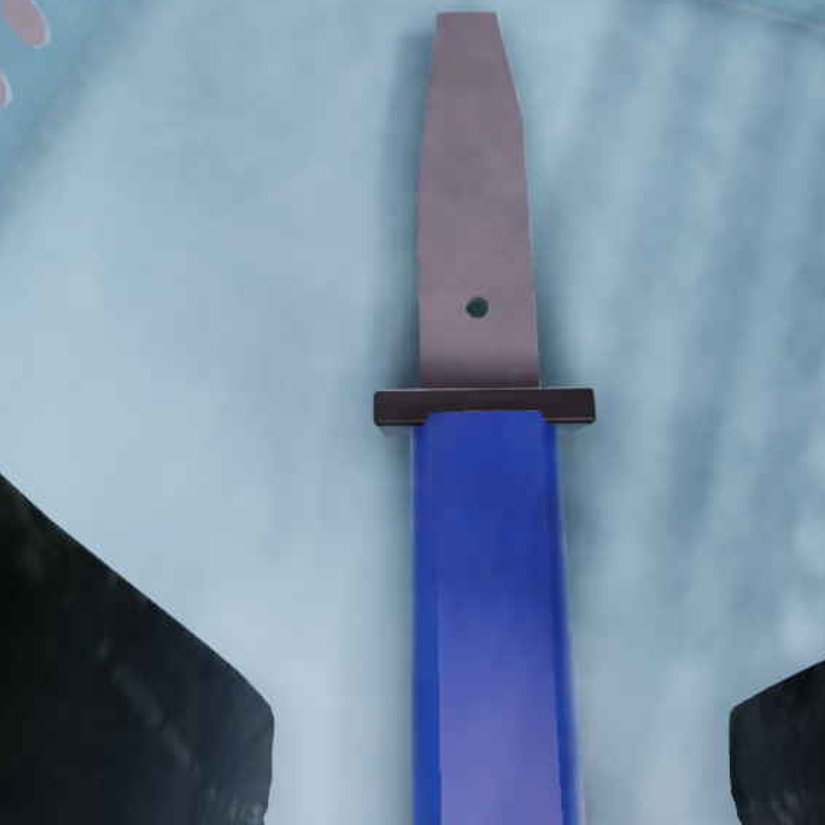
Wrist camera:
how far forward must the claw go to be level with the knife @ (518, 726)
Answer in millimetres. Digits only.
6
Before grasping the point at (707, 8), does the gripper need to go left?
no
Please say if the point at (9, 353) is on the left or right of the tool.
left
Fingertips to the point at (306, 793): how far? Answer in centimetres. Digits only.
4.6
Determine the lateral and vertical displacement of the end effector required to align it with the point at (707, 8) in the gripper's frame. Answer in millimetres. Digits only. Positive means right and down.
(57, -125)
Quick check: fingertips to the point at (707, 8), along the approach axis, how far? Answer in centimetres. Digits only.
5.8
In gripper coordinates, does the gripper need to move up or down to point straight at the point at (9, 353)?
up
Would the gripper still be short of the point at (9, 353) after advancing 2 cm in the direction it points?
yes
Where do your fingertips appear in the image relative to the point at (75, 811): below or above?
above
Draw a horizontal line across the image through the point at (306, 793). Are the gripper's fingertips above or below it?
above
